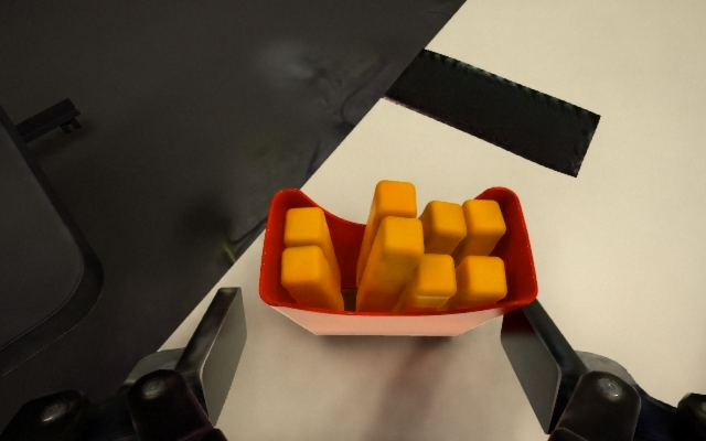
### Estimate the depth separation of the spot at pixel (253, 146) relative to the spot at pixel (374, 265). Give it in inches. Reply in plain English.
Estimated 42.8 in.

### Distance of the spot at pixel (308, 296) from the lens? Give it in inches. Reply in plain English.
Roughly 4.8 in.

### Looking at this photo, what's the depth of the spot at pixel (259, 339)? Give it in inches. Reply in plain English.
Close to 6.7 in.

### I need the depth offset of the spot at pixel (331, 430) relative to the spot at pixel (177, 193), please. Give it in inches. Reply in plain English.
Depth difference is -38.3 in.

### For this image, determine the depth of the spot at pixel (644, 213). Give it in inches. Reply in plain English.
Roughly 7.7 in.

